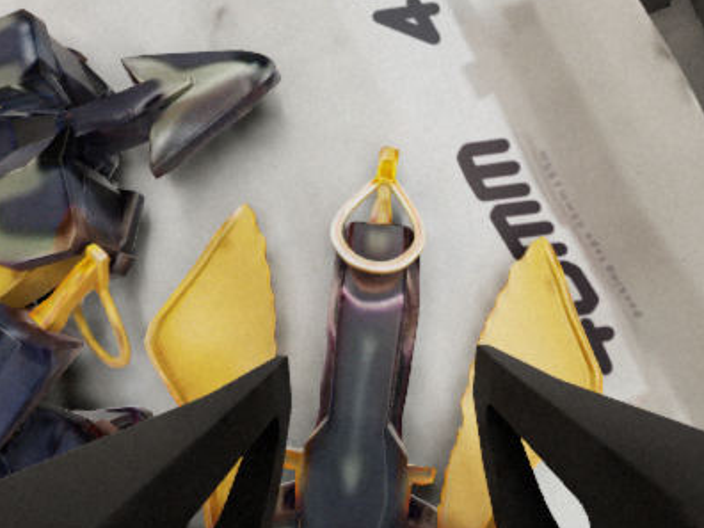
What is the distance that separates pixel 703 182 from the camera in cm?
19.7

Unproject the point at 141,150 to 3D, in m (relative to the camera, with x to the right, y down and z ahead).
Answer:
(-0.087, -0.048, 0.221)

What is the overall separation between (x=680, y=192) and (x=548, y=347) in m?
0.09

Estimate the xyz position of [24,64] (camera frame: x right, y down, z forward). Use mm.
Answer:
(-112, -69, 186)

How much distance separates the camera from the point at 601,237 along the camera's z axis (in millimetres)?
200

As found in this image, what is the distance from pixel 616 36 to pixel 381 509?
0.20 meters

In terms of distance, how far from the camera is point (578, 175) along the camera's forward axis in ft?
0.66

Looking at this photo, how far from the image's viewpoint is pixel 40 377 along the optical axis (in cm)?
15.9

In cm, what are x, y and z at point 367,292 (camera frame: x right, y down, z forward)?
(0.6, 1.0, 17.6)

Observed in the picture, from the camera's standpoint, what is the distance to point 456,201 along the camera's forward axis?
0.21 metres

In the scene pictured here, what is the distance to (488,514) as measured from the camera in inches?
7.14

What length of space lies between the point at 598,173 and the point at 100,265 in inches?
7.32

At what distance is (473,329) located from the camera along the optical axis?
0.665 feet

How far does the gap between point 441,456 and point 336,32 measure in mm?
178

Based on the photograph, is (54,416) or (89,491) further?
(54,416)

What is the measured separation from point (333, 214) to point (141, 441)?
0.499ft

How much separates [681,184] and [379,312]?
134 mm

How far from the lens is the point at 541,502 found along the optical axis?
0.307ft

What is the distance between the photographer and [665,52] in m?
0.20
